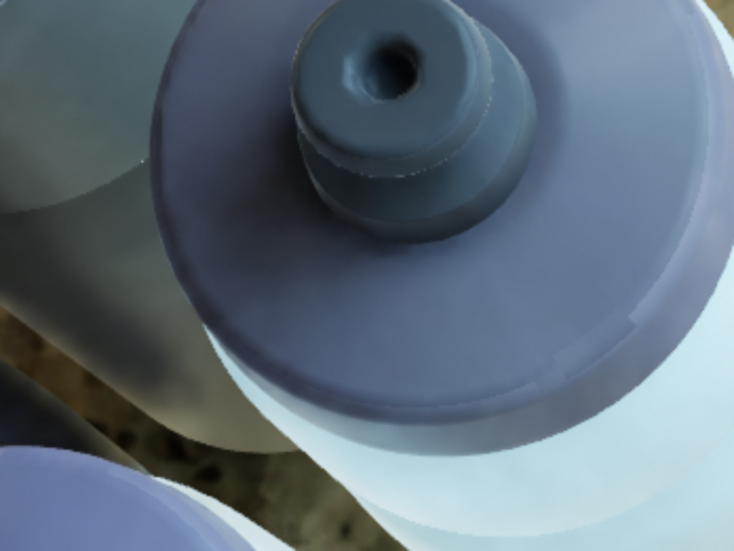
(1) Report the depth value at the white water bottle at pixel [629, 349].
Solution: 372 mm
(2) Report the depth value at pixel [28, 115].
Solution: 419 mm
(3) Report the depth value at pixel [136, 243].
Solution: 472 mm
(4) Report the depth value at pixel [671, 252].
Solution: 370 mm
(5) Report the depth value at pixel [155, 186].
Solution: 385 mm
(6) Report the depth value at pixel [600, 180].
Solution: 370 mm
